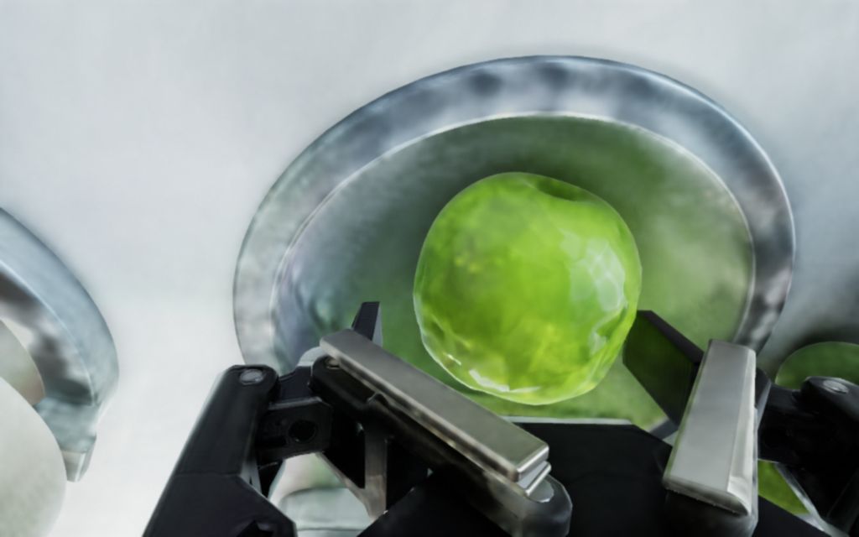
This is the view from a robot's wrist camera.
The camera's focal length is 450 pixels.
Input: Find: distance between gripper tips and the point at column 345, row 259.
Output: 6.0 centimeters.
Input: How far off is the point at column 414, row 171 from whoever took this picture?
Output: 16.1 centimeters, roughly.
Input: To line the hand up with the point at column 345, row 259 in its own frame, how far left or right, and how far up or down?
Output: It's 5.8 centimeters to the left and 1.6 centimeters up in the gripper's frame.
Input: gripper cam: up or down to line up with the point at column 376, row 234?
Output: It's up.
